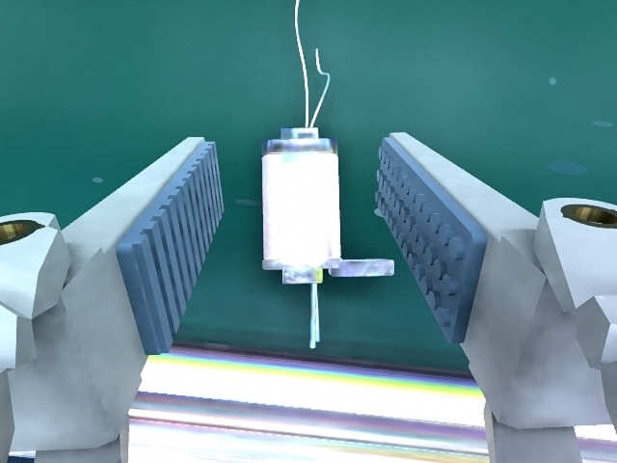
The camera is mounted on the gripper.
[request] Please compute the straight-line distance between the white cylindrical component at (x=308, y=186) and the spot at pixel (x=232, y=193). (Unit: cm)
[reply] 3.4
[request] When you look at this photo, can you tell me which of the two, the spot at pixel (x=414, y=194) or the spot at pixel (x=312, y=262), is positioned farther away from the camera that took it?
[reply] spot at pixel (x=312, y=262)
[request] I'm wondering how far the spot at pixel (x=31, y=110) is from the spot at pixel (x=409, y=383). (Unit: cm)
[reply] 16.5
